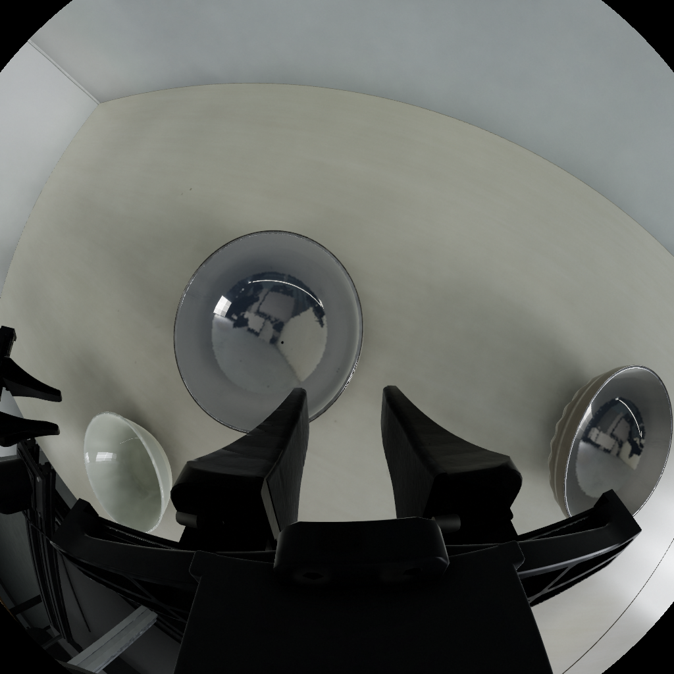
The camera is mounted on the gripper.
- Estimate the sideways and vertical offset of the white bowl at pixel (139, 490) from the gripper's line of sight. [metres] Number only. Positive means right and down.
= (-0.235, 0.186)
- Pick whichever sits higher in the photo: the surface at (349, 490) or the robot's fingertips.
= The robot's fingertips.
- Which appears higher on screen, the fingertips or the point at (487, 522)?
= The fingertips.
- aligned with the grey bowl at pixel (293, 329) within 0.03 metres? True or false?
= False.
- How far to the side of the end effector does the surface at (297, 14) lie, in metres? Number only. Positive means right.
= -0.047
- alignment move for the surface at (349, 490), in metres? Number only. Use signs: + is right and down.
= (0.006, 0.138)
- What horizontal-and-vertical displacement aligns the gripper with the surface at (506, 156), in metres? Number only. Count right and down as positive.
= (0.183, -0.171)
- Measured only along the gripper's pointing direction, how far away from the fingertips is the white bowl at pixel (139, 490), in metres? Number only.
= 0.070
